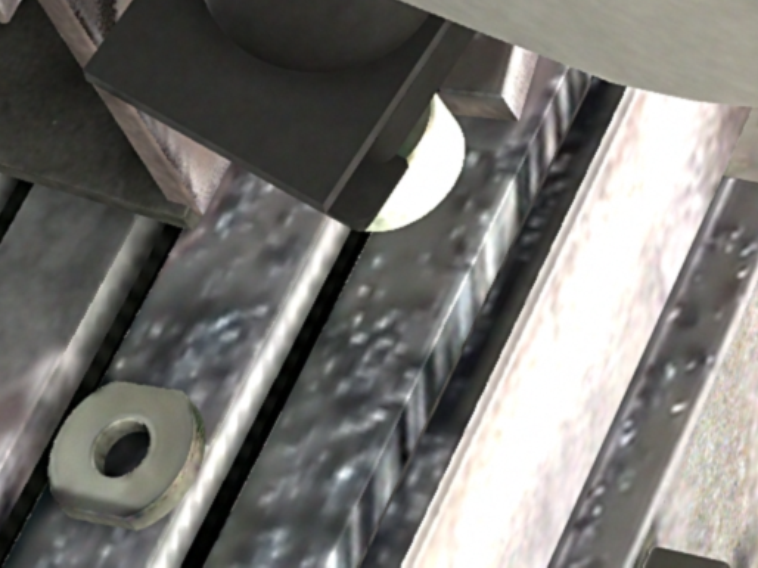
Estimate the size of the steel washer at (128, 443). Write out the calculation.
Actual span ≈ 4.2 cm
Endpoints: (113, 526), (140, 383)
Apparent span = √((140 - 113)² + (526 - 383)²) = 146 px
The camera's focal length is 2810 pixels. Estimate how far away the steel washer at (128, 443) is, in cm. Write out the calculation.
Depth = focal length × actual span / apparent span = 2810 × 4.2 / 146 = 80.8 cm
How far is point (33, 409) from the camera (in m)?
0.804
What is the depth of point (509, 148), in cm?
78.1
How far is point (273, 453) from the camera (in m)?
0.755
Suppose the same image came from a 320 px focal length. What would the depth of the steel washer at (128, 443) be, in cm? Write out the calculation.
Depth = focal length × actual span / apparent span = 320 × 4.2 / 146 = 9.2 cm
